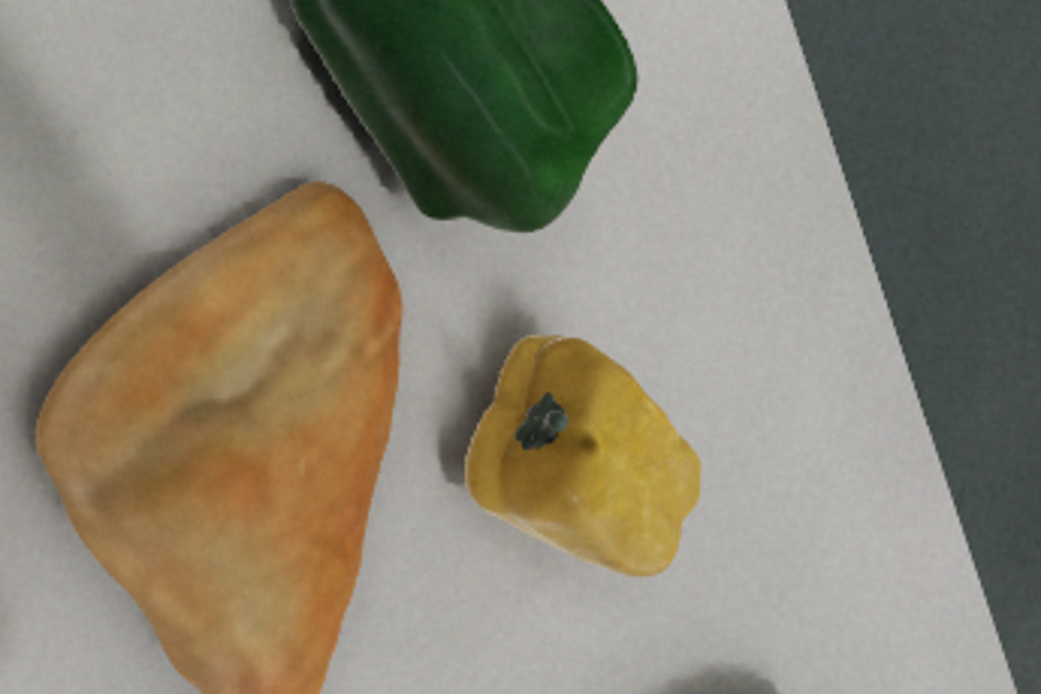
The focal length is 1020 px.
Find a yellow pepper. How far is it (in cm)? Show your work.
Location: (617, 478)
Edge pixels: (548, 542), (632, 374)
Span in pixels = √((632 − 548)² + (542 − 374)²) = 188 px
True span ≈ 5.8 cm
Distance from the camera = focal length × true span / span in pixels = 1020 × 5.8 / 188 = 31.5 cm
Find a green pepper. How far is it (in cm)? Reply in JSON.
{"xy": [417, 55], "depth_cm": 23.8}
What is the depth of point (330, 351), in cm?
26.0
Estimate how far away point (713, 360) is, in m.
0.424
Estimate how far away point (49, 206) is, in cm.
24.1
